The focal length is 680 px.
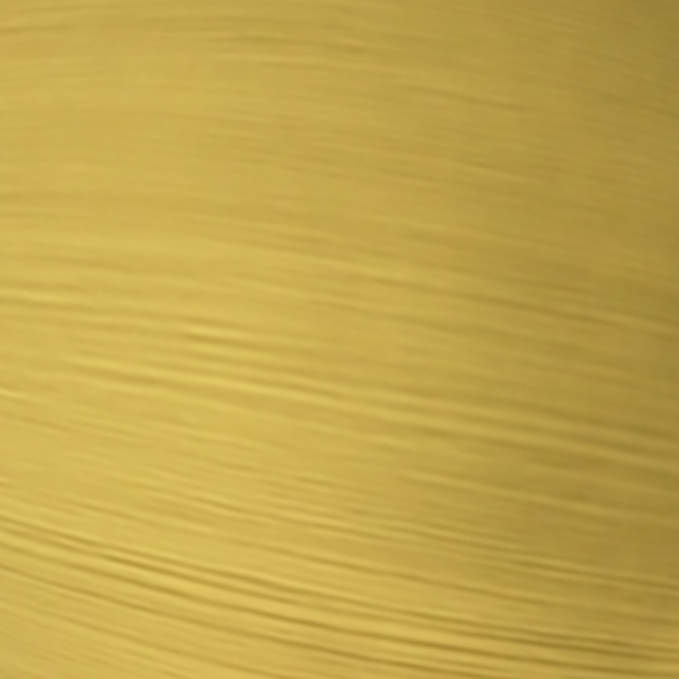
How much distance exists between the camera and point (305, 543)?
0.193m

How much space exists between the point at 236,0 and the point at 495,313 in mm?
123

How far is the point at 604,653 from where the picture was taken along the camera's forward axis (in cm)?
17.8

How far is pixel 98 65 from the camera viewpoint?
19.9 centimetres

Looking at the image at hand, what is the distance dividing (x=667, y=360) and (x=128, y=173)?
0.166m

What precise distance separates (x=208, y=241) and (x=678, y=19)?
151 mm

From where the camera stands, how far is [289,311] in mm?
191

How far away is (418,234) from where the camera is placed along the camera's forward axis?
18.4cm

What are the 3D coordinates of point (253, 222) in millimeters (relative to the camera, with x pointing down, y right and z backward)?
(-34, -24, -192)

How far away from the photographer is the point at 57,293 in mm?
204

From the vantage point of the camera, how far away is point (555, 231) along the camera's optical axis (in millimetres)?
178

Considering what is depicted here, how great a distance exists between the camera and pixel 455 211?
18.2 centimetres

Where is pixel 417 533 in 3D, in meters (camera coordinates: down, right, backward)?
(0.055, 0.022, -0.187)

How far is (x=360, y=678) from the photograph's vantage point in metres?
0.192

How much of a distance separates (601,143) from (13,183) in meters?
0.180

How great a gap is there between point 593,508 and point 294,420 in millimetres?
89

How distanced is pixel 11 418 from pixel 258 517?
91 millimetres

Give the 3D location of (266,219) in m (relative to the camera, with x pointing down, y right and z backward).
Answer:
(-0.034, -0.021, -0.191)
